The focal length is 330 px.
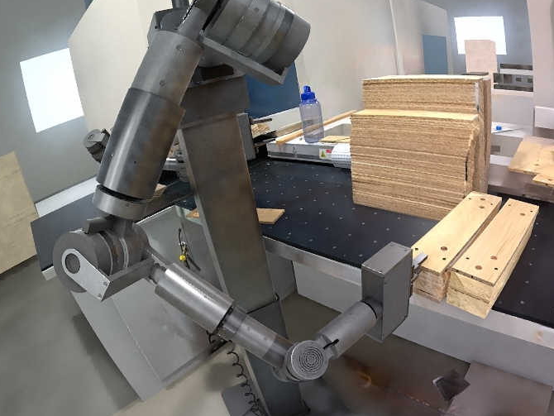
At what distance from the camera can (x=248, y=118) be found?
1.012 meters

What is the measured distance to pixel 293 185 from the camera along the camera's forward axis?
1344 millimetres

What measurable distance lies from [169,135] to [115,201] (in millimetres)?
105

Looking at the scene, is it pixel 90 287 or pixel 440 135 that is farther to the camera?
pixel 440 135

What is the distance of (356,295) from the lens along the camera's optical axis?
5.746 feet

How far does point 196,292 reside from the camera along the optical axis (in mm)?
432

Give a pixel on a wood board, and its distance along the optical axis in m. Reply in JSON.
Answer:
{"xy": [451, 234], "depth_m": 0.627}

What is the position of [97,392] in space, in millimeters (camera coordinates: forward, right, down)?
(1519, -1069, 1086)

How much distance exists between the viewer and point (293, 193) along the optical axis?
4.162ft

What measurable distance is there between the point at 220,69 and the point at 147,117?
307 millimetres

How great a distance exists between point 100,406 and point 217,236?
1.460m

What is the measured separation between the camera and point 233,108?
700mm

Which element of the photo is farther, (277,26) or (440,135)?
(440,135)

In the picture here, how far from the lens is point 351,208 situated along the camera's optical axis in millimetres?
1060

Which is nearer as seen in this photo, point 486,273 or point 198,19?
point 198,19

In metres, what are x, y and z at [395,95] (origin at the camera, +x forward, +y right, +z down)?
(0.926, 0.366, -0.349)

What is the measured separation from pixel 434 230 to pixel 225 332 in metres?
0.489

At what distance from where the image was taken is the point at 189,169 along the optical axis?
0.810 metres
